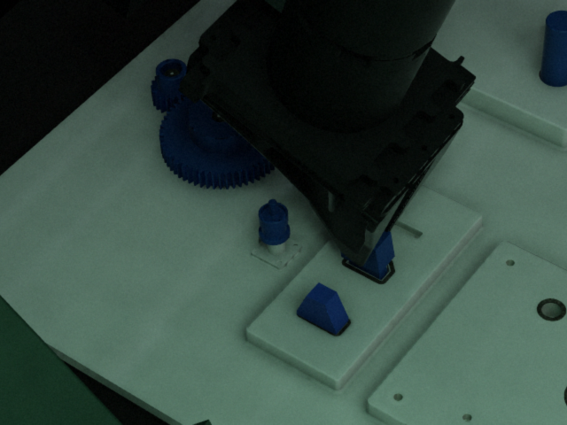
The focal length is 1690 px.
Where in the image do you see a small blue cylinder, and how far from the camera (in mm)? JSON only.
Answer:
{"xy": [555, 61], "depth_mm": 813}

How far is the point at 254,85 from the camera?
2.158ft

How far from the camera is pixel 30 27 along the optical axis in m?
0.903

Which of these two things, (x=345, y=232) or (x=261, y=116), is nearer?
(x=261, y=116)

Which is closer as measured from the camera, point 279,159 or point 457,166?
point 279,159

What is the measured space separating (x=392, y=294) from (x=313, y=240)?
0.055 metres

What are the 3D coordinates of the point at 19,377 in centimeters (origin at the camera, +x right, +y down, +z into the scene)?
(-2.8, 1.7, 17.8)

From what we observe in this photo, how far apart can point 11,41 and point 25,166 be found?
0.102 meters

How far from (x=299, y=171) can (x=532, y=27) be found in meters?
0.199

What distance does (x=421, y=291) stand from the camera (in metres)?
0.752

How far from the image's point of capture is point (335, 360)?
723 mm

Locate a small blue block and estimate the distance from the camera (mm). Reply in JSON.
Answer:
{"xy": [330, 310], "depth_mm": 726}

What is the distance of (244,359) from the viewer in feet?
2.416

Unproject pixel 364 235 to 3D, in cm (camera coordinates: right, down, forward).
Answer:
(3.5, 1.0, 72.0)

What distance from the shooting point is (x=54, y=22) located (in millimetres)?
905

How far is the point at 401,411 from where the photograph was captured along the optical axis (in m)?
0.703

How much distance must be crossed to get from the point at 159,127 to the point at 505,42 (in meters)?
0.179

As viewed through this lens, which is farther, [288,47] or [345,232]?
[345,232]

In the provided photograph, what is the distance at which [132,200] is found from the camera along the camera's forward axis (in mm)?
804
